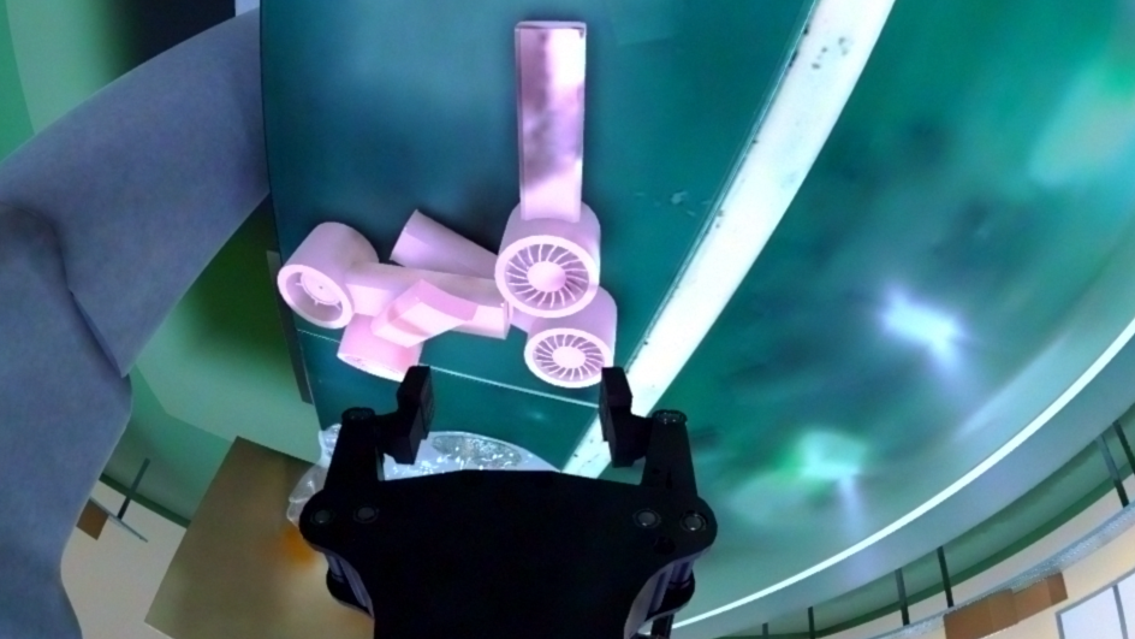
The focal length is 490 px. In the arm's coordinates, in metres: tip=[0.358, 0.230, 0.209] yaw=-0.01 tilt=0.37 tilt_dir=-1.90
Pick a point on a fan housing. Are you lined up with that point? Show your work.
Fan housing: pixel (541, 254)
Spot straight below the gripper: (554, 180)
Gap right in the picture ~ -0.006 m
Gap up in the picture ~ -0.043 m
Picture right, in the arm's axes = (cos(yaw), sin(yaw)) = (cos(-0.01), sin(-0.01)) = (1.000, -0.010)
Picture up, in the arm's axes = (-sin(yaw), cos(yaw)) = (0.010, 1.000)
Move = gap right * picture right + gap up * picture up = -0.006 * (1.000, -0.010) + (-0.043) * (0.010, 1.000) = (-0.006, -0.043) m
New position = tip + move = (0.358, 0.230) + (-0.006, -0.043) = (0.352, 0.187) m
Length of the move = sqrt((-0.006)**2 + (-0.043)**2) = 0.043 m
Lined up (within 0.02 m)? 0.043 >= 0.02, so no
